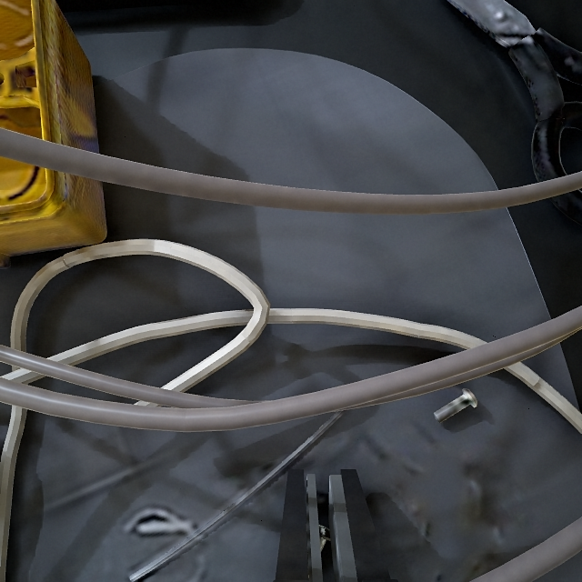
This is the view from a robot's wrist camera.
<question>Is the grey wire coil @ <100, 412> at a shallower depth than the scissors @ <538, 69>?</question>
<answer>yes</answer>
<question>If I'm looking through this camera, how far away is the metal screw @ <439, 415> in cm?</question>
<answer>14.8</answer>
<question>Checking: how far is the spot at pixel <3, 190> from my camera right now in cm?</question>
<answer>16.0</answer>
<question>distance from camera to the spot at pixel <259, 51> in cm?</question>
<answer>17.0</answer>
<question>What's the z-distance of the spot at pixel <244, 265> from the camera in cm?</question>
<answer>16.0</answer>
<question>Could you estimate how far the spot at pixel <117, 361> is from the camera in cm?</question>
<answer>15.6</answer>
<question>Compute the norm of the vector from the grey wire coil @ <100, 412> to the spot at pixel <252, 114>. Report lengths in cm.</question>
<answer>11.8</answer>
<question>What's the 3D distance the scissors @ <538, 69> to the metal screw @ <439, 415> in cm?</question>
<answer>10.5</answer>
